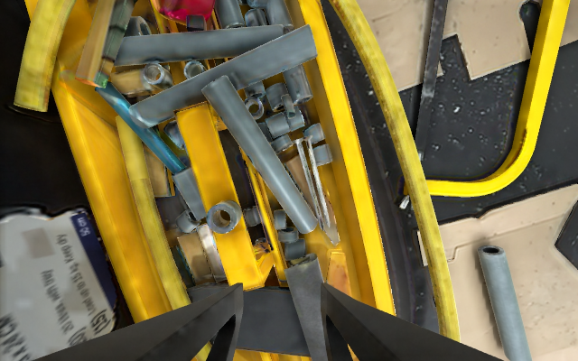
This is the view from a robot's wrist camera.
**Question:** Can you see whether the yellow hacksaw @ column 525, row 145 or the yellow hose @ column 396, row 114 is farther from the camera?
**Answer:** the yellow hacksaw

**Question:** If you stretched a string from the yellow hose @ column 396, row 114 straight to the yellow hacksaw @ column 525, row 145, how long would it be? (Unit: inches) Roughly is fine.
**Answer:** approximately 6 inches

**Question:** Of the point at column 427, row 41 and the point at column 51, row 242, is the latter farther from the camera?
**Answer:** no

